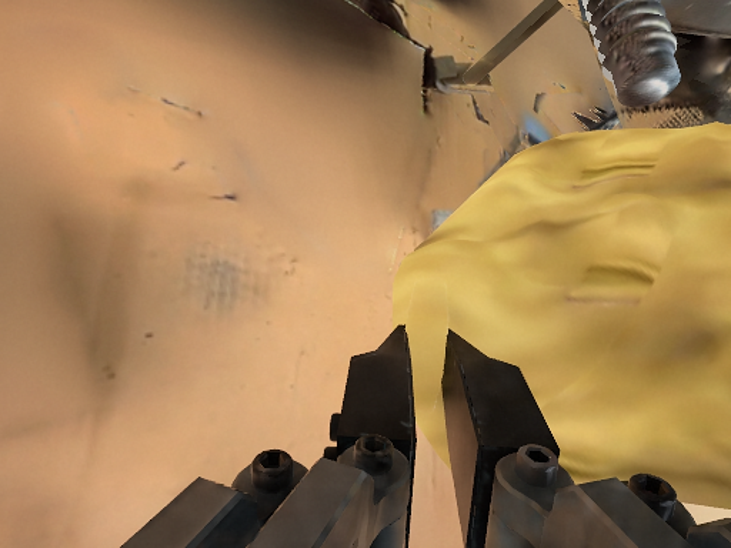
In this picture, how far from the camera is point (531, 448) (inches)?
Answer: Around 2.6 inches.
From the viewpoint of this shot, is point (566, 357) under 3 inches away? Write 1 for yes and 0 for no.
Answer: 0
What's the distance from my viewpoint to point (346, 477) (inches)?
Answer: Roughly 2.1 inches.
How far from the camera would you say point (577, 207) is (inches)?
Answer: About 6.4 inches.
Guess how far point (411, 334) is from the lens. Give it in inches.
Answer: The camera is 4.7 inches from point (411, 334).
